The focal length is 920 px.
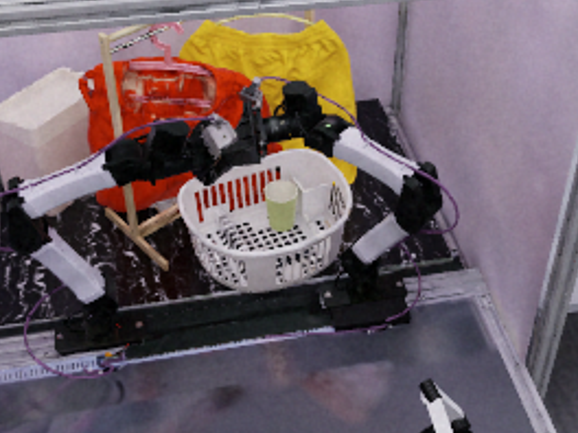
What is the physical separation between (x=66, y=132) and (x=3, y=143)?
0.17 metres

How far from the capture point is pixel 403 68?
272.3 cm

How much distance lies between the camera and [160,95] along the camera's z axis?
7.141 feet

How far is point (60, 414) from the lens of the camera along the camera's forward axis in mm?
1981

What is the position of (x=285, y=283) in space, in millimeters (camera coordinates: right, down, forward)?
(-7, 159, 2212)

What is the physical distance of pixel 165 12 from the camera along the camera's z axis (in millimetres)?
1321

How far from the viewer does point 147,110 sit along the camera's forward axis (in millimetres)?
2175

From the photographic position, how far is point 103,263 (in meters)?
2.31

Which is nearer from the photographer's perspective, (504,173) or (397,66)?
(504,173)

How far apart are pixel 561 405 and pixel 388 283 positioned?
102.2 centimetres

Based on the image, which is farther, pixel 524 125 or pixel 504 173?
pixel 504 173

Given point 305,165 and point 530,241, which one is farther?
point 305,165

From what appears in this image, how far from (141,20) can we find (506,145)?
0.96 metres

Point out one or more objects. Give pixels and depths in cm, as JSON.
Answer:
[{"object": "light green mug", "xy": [281, 197], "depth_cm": 238.4}, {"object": "white plastic basket", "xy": [311, 182], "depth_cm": 241.7}, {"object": "wooden clothes rack", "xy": [156, 224], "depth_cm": 238.7}]

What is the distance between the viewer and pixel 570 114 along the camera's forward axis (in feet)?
5.38

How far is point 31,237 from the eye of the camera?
72.10 inches

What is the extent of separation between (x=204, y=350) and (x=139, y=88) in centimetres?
63.4

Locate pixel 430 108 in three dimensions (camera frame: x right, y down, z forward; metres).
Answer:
(0.392, -0.300, 2.539)
